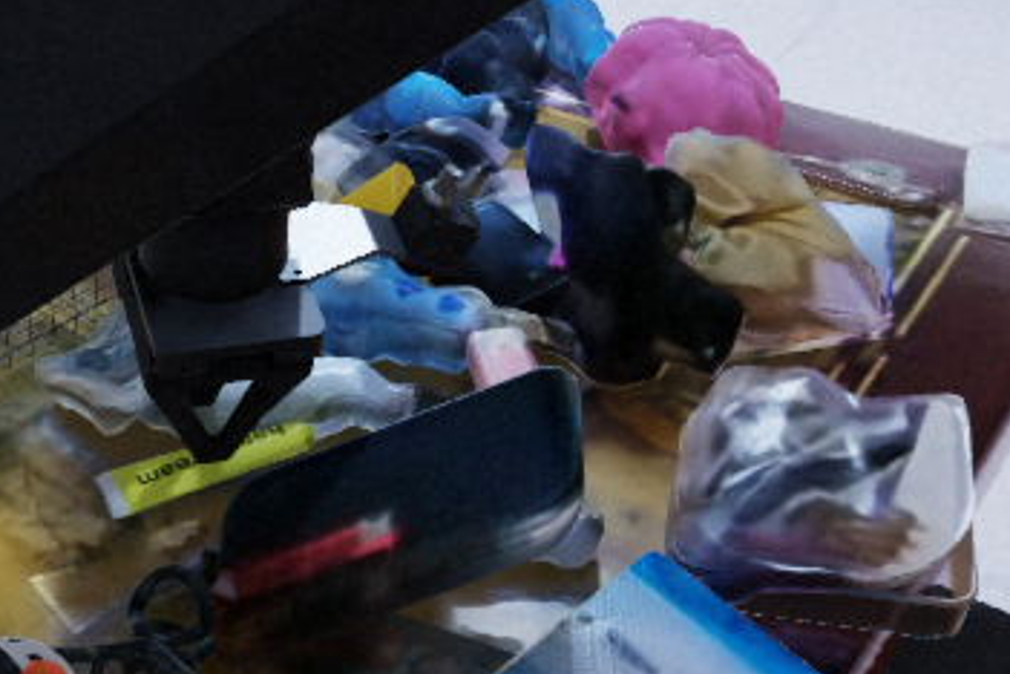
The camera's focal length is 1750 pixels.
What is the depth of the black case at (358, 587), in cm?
66.4
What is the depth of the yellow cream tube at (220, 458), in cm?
76.8
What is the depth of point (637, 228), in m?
0.794
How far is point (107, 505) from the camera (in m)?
0.749
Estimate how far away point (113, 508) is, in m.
0.747
